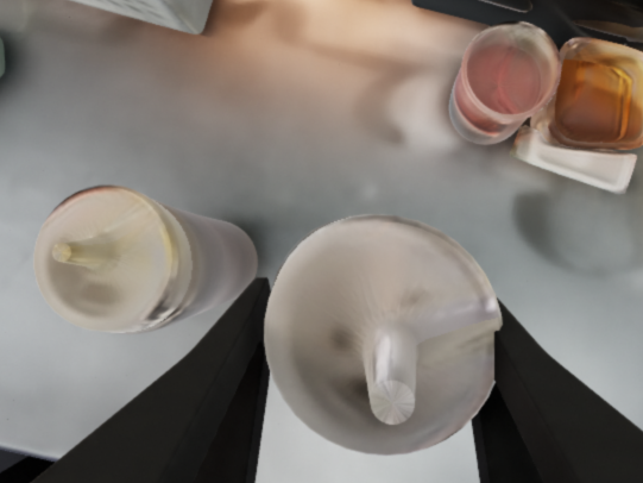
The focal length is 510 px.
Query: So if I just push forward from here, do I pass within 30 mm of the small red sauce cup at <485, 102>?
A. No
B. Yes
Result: A. No
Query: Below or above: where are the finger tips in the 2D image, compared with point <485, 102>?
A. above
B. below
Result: B. below
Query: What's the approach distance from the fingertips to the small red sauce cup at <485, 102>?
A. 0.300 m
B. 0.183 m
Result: B. 0.183 m
